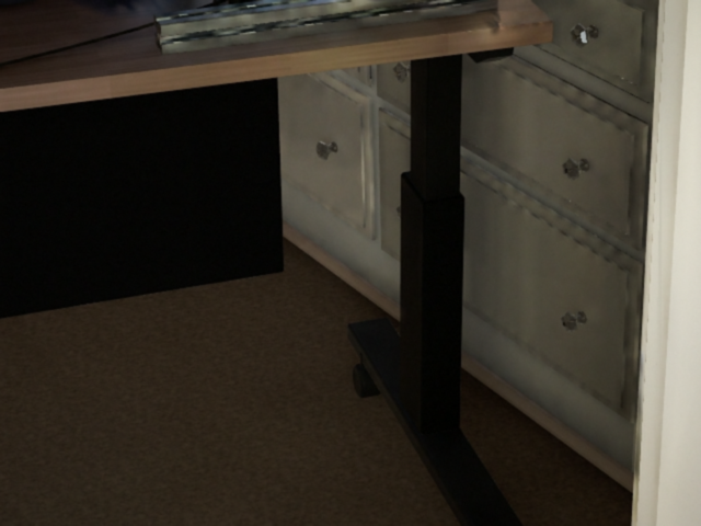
Q: The point at (502, 64) is how far from the camera? Measure in metres. Leave out the unit.
A: 2.87
Q: The point at (277, 311) is how far from the camera? Measure in metres. Leave out the unit.
A: 3.40
Q: The point at (506, 67) is how far from the camera? Measure in metres. Leave out the unit.
A: 2.86
Q: The point at (451, 258) is how far from the camera? Measure in metres. Leave out the unit.
A: 2.77
Q: The point at (61, 457) is how far from the camera? Measure in metres. Leave out the unit.
A: 3.02
Q: The point at (345, 15) is how far from the camera? Measure in metres. Leave out the unit.
A: 2.31
Q: Say the depth of the point at (340, 185). Measure in metres. Leave out the unit.
A: 3.40
